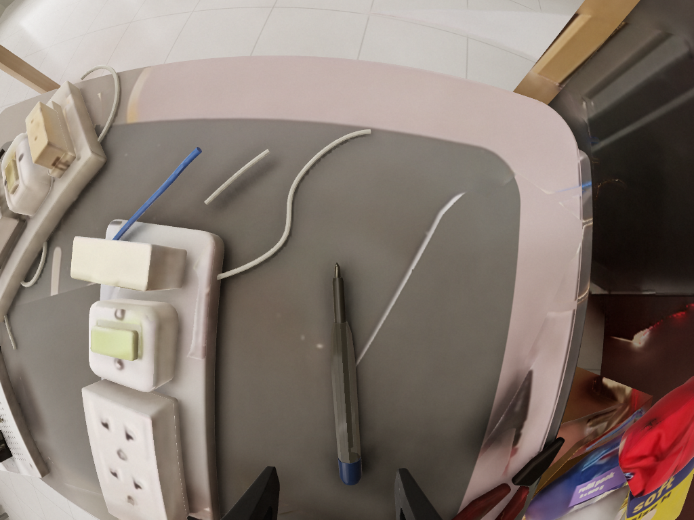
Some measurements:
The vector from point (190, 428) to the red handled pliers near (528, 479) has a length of 21.1 centimeters.
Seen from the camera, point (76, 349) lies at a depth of 15.6 centimeters.
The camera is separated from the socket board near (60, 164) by 13.5 centimeters.
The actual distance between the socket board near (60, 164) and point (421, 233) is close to 23.1 centimeters.
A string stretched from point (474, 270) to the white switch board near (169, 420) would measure 17.9 centimeters.
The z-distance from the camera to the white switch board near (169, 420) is 12.8 centimeters.
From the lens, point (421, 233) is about 15.9 centimeters away.
